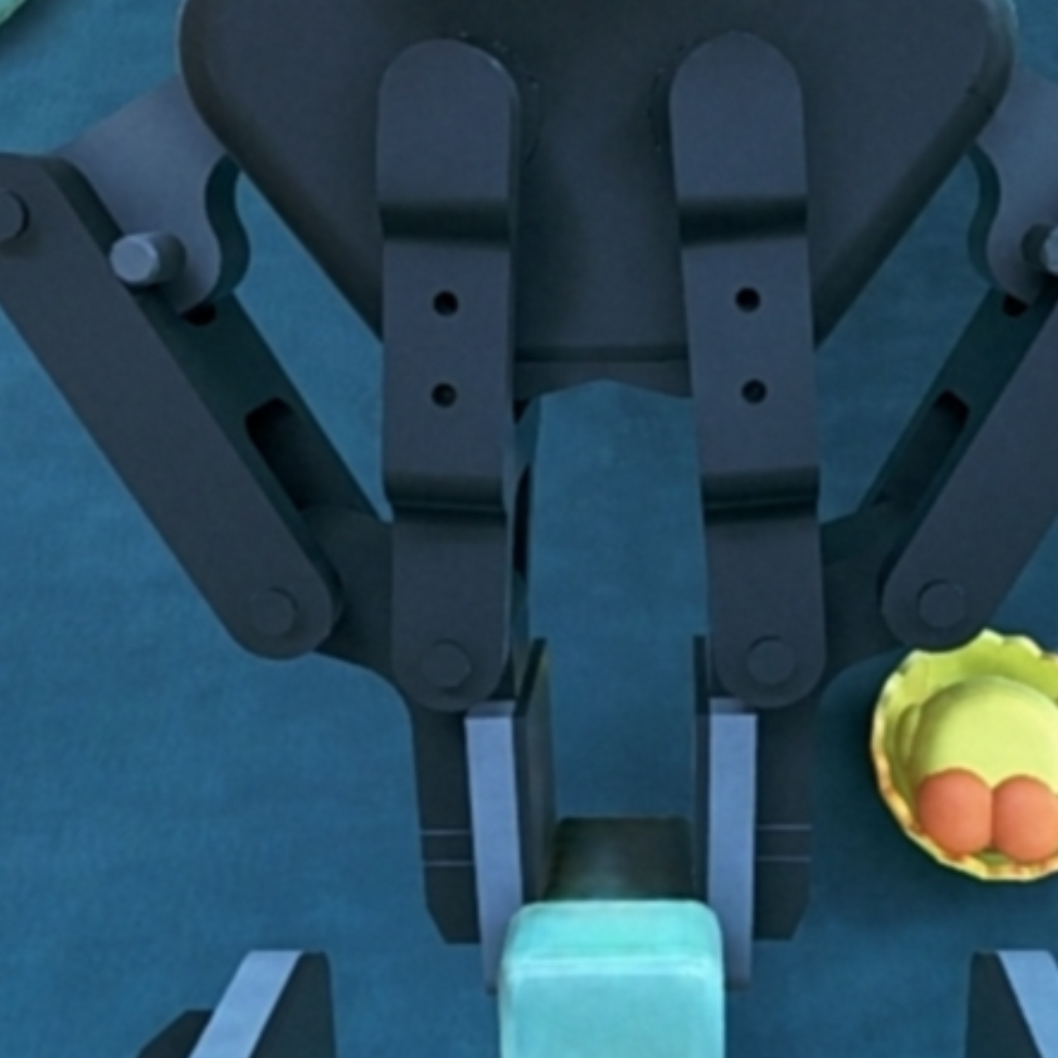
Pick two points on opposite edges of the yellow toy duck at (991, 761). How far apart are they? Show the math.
Actual size ~ 3.1 cm
Opposite edges: (981, 852), (1001, 676)
Size in pixels = sqrt((1001 - 981)**2 + (852 - 676)**2) = 177 px
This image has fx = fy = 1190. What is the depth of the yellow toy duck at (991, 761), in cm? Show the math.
Depth = focal length * actual size / size in pixels = 1190 * 3.1 / 177 = 20.8 cm
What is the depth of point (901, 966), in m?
0.217
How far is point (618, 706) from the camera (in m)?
0.243
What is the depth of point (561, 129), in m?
0.117
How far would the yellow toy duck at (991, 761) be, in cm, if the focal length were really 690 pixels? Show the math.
Depth = focal length * actual size / size in pixels = 690 * 3.1 / 177 = 12.1 cm
